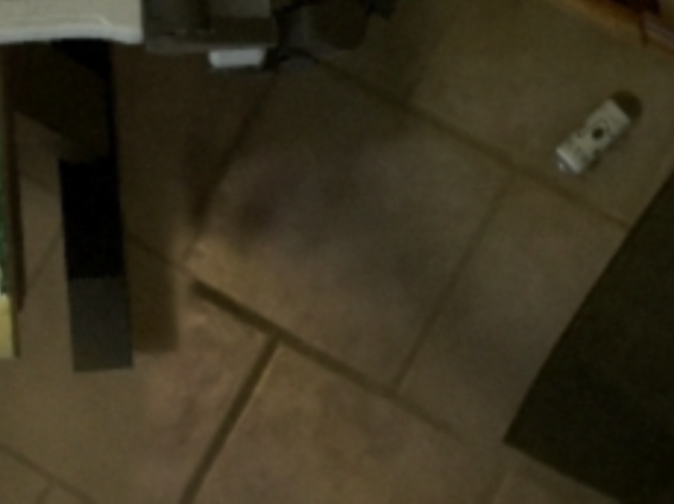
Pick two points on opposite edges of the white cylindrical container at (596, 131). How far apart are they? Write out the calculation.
Actual span: about 9.6 cm
Edge pixels: (559, 166), (621, 110)
Apparent span = sqrt((621 - 559)^2 + (166 - 110)^2) = 84 px
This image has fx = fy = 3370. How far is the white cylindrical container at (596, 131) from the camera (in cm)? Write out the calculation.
Distance from the camera = focal length * actual span / apparent span = 3370 * 9.6 / 84 = 385.1 cm
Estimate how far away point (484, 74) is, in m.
3.981
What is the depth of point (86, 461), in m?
3.983
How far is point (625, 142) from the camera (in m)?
3.946
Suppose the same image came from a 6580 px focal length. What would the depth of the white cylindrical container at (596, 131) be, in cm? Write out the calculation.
Distance from the camera = focal length * actual span / apparent span = 6580 * 9.6 / 84 = 752.0 cm
